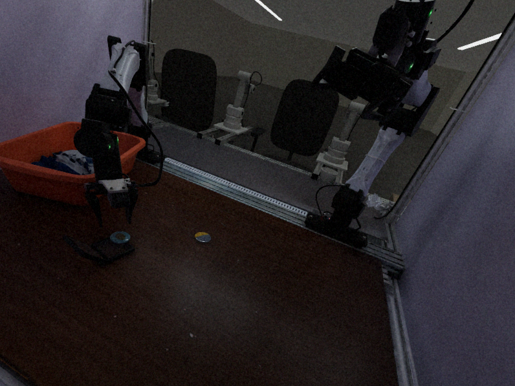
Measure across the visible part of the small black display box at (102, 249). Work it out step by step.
True span ≈ 12.8 cm
Edge pixels: (73, 249), (133, 251)
Apparent span = √((133 − 73)² + (251 − 249)²) = 60 px
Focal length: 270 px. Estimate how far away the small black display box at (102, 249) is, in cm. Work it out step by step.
Depth = focal length × true span / apparent span = 270 × 12.8 / 60 = 57.6 cm
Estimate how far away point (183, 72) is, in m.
1.934
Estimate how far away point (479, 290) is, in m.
0.487
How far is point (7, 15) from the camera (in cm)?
70.4
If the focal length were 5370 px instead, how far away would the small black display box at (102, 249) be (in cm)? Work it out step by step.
Depth = focal length × true span / apparent span = 5370 × 12.8 / 60 = 1145.6 cm
